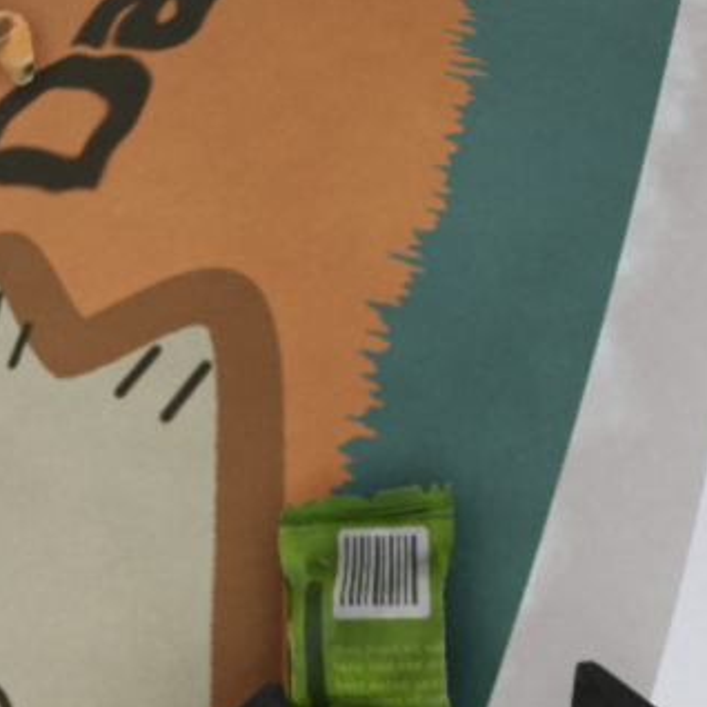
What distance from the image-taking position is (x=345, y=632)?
11.1cm

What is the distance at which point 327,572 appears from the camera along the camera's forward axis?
0.403 ft

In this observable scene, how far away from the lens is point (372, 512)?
128 mm

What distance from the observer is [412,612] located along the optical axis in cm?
11.3

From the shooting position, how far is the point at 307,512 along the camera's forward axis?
12.9cm

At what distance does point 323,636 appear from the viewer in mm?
111

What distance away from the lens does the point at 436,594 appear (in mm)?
116
